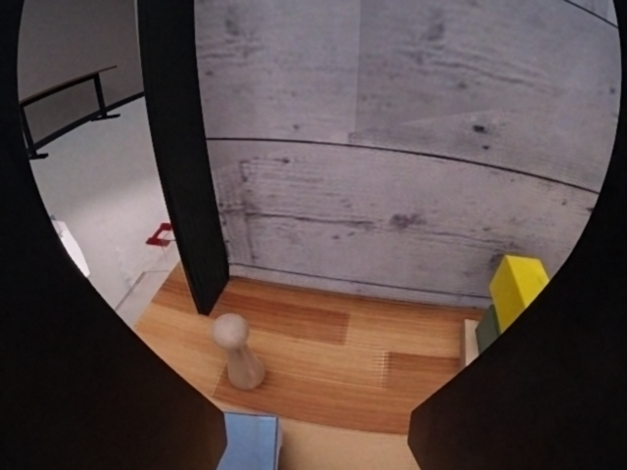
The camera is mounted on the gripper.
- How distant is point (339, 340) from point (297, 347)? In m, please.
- 0.030 m.
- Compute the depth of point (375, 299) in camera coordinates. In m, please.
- 0.228 m.
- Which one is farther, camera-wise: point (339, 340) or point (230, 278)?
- Point (230, 278).
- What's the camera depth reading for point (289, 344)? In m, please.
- 0.196 m.
